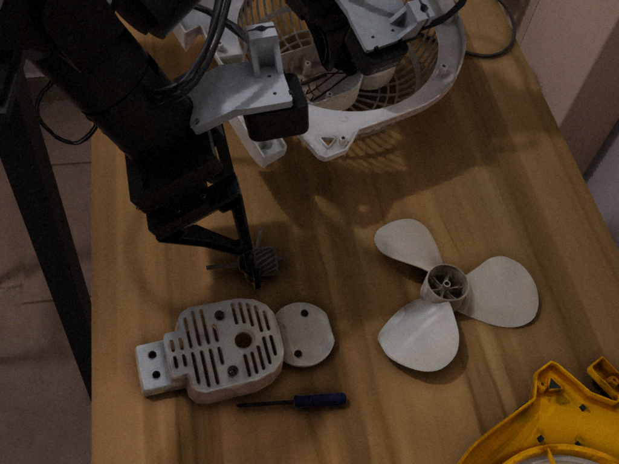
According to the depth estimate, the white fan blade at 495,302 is 63 centimetres from the camera.
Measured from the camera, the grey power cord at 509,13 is 88 centimetres away.
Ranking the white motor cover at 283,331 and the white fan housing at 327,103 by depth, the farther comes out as the white fan housing.
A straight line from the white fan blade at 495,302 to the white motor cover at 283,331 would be 19 centimetres long.
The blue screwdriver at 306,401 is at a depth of 56 centimetres.
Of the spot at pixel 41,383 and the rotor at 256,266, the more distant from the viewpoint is the spot at pixel 41,383.
